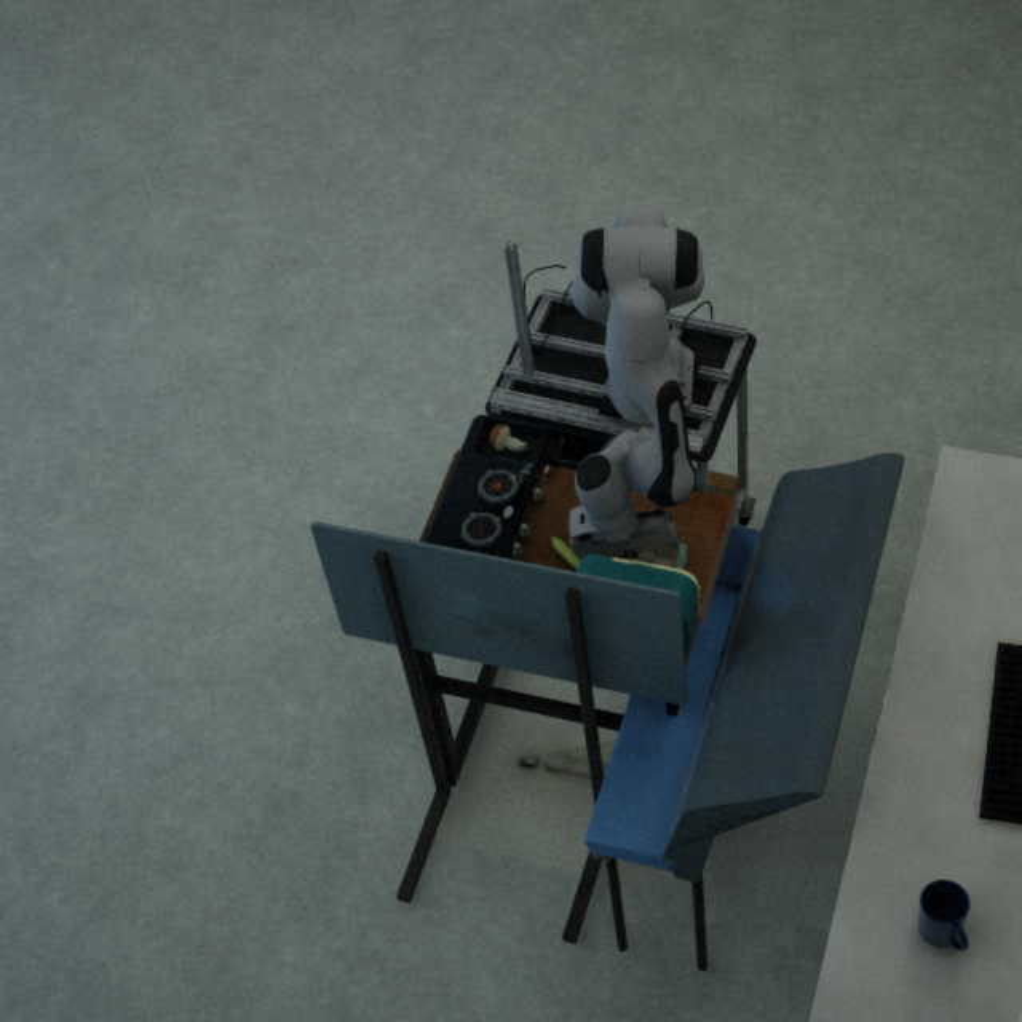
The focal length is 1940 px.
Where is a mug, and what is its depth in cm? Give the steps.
Location: (949, 907)
Edges: (942, 948), (945, 880)
Span in the image = √((945 - 942)² + (948 - 880)²) = 68 px
Physical span ≈ 11.4 cm
Distance = focal length × physical span / span in the image = 1940 × 11.4 / 68 = 325.2 cm
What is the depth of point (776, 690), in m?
3.467
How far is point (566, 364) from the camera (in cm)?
415.5
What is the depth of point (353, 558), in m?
3.647
